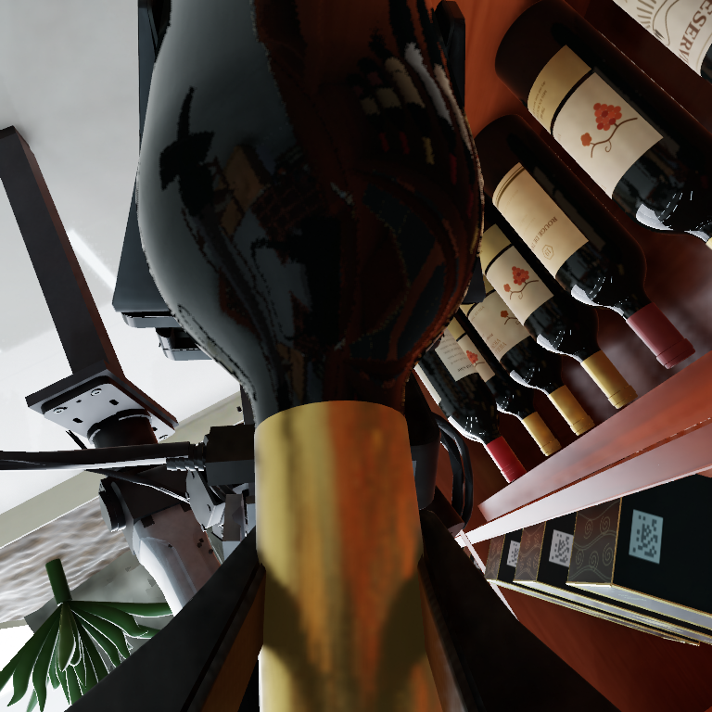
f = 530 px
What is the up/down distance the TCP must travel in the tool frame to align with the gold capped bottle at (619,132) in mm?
51 mm up

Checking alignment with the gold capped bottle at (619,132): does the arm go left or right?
right

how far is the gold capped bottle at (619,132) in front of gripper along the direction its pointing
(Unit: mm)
346 mm

